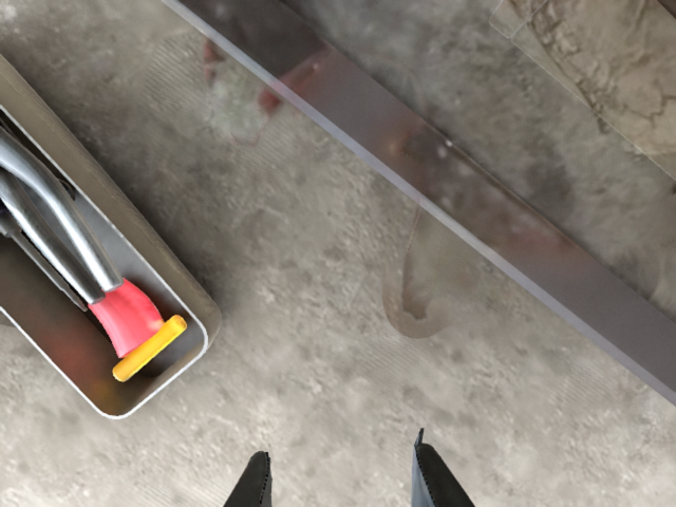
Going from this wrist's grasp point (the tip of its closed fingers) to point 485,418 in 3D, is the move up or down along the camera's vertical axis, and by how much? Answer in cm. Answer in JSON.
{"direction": "down", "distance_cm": 5.6}

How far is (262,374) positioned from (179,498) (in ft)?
0.313

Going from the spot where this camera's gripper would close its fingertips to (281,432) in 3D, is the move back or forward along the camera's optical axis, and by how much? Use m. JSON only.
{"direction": "forward", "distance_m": 0.154}

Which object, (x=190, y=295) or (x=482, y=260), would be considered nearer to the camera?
(x=190, y=295)

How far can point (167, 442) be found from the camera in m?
0.244

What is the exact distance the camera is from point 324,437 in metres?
0.249

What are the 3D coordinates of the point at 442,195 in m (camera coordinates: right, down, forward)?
(0.063, -0.035, 0.237)

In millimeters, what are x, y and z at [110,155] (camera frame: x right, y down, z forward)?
(-134, -57, 230)

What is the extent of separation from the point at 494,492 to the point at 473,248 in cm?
16.1

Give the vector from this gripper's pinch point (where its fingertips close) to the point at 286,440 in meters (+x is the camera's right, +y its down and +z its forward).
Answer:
(-0.033, 0.068, 0.154)

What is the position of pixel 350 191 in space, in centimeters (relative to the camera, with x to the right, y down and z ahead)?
(0.7, -3.7, 23.8)

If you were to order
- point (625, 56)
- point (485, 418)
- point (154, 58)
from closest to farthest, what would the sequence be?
1. point (625, 56)
2. point (154, 58)
3. point (485, 418)

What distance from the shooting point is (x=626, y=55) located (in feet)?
0.631

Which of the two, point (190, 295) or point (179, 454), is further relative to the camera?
point (179, 454)

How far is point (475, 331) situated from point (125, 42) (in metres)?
0.271

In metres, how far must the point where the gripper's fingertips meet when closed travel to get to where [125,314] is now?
0.169

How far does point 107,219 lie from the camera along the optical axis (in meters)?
0.186

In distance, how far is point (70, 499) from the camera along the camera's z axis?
24.5 centimetres

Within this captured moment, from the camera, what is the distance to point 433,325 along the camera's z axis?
24.6cm

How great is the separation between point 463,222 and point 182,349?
184mm

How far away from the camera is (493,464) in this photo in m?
0.255

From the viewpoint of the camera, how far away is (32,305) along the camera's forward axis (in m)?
0.211

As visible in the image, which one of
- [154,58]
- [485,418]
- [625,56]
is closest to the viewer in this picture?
[625,56]

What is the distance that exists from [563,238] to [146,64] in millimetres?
270

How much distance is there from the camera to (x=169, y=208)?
23.4 cm

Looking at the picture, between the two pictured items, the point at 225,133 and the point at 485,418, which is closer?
the point at 225,133
